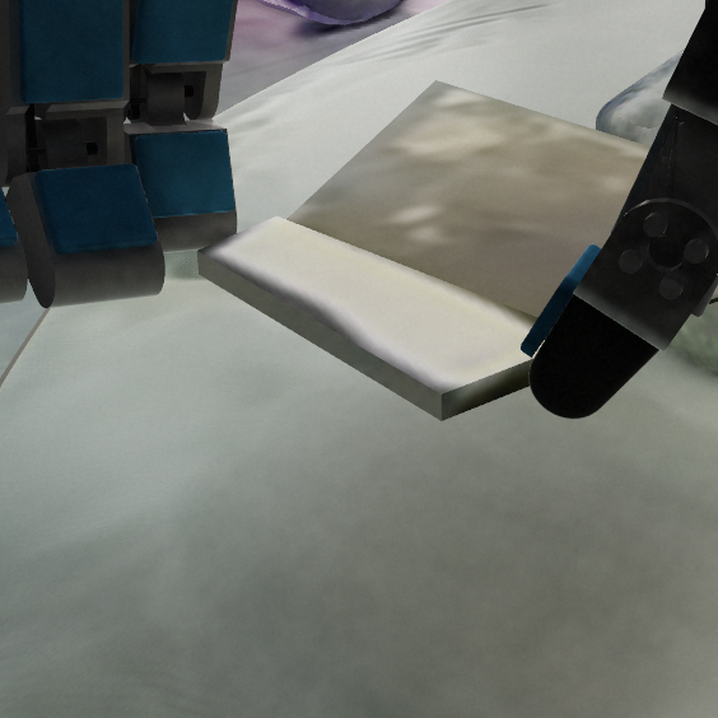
Question: am i right that the surface at (121, 43) is further from camera than the surface at (211, 558)
Write 1 for yes and 0 for no.
Answer: 0

Question: From the camera's point of view, is the surface at (396, 542) or the surface at (536, 251) farther away?
Answer: surface at (396, 542)

Question: What's the z-distance of the surface at (233, 441) from the camera? [millimetres] Just the number.
Answer: 482

Question: What distance separates the surface at (448, 545) from the camera? [millimetres] Just the number.
Answer: 432

Question: Say the depth of the surface at (518, 649). [millimetres] Just the number.
Answer: 398

Question: how far between the surface at (518, 649) and the surface at (536, 251)
[millimetres] Just the number.
Answer: 93

